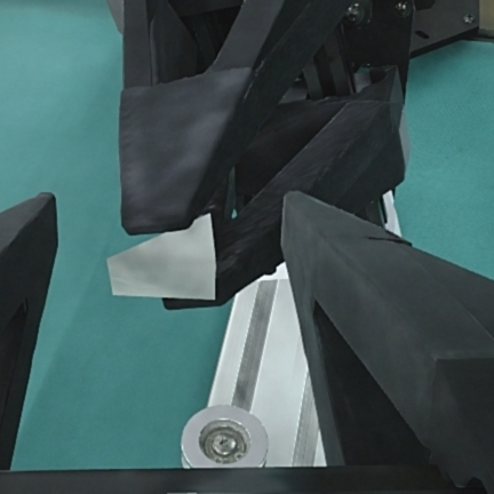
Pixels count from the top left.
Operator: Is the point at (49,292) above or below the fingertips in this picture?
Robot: below
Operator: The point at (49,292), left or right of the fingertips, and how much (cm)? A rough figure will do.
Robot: 6 cm left
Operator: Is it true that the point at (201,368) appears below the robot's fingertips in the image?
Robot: yes
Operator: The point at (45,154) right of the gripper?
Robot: no
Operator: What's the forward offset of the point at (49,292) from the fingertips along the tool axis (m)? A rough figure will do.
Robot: 0.23 m
